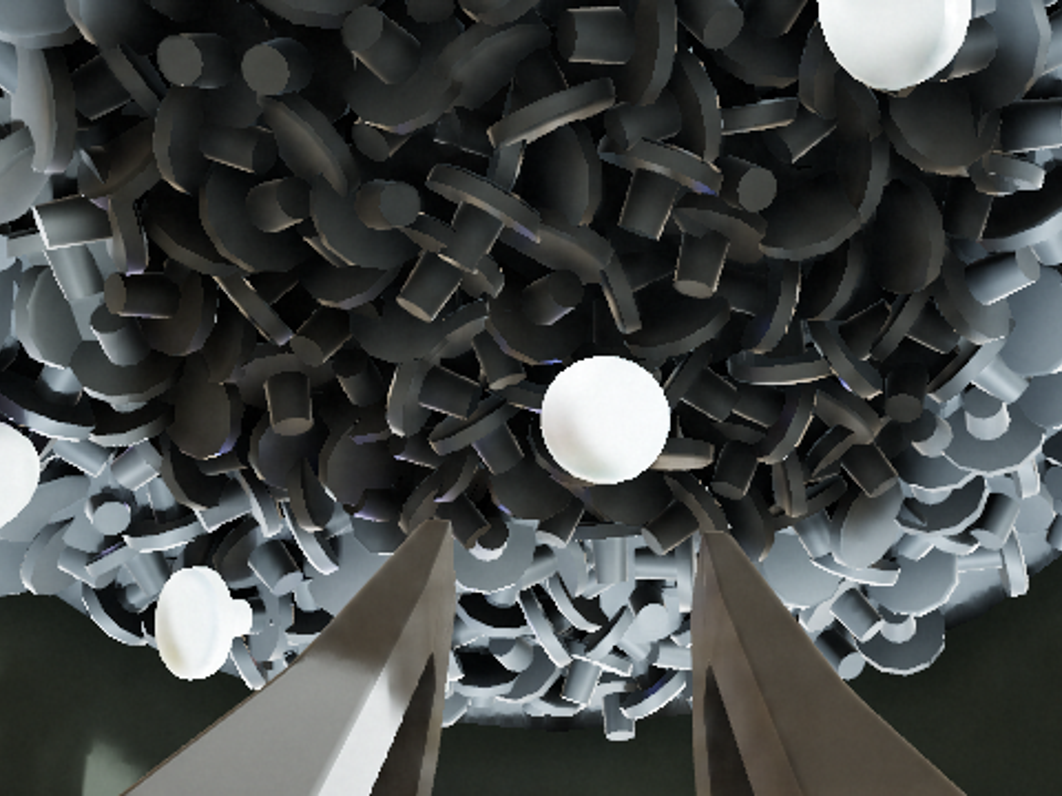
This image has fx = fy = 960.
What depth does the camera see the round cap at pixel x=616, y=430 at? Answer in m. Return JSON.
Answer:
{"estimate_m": 0.12}
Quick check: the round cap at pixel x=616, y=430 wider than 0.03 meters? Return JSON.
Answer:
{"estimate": false}
